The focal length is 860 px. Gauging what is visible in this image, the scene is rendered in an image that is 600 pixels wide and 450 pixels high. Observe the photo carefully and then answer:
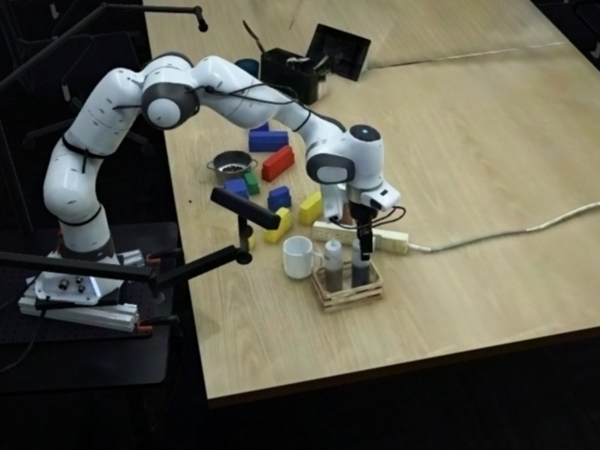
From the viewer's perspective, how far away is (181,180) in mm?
2647

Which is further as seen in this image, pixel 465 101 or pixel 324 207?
pixel 465 101

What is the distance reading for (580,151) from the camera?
8.842 feet

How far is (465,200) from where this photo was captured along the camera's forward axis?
8.274 feet

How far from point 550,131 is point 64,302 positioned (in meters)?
1.613

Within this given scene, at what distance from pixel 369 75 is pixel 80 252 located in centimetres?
142.2

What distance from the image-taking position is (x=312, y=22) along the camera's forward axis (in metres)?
3.441

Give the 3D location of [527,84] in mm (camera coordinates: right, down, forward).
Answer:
(796, -491, 3016)

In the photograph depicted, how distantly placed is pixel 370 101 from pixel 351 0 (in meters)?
0.801

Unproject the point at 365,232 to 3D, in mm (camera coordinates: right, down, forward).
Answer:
(156, 18, 2043)

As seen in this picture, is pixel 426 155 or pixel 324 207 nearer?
pixel 324 207

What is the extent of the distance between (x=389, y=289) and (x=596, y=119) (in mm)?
1075

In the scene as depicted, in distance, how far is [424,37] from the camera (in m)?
3.307

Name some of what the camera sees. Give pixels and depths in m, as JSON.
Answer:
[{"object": "wooden crate", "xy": [341, 297], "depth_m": 2.171}, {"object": "white mug", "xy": [300, 261], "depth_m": 2.237}, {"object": "long blue toy brick", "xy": [262, 139], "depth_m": 2.721}, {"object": "metal pot", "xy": [225, 161], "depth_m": 2.681}, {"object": "black box", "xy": [291, 70], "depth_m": 2.936}, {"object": "white cord", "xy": [547, 223], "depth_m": 2.411}]

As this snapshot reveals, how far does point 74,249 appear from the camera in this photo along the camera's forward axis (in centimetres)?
207.9

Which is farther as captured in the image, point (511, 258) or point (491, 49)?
point (491, 49)

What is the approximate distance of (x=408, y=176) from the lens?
2624mm

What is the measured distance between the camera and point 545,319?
2.142 metres
